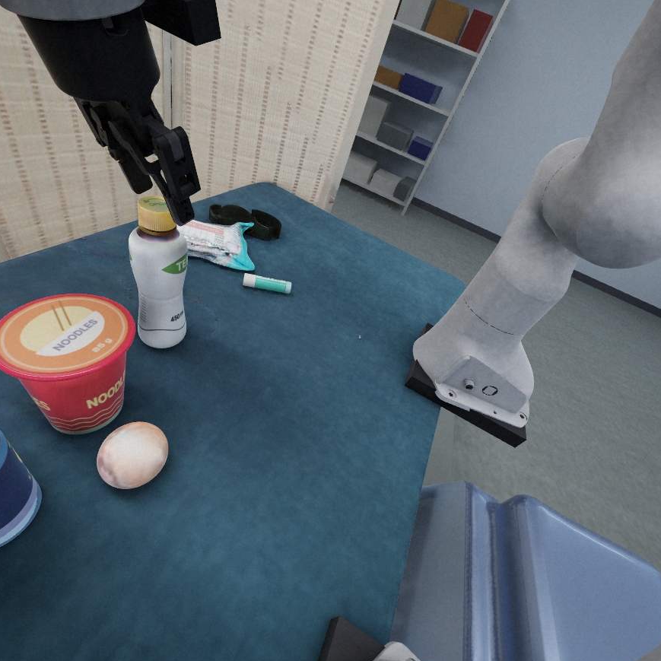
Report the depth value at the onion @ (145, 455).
31.6 cm
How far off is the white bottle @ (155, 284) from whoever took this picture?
38.4 cm
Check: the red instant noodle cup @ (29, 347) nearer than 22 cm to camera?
no
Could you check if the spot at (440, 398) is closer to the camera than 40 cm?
no
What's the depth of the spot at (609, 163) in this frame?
30.7 cm
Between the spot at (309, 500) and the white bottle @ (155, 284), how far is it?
31.6 cm
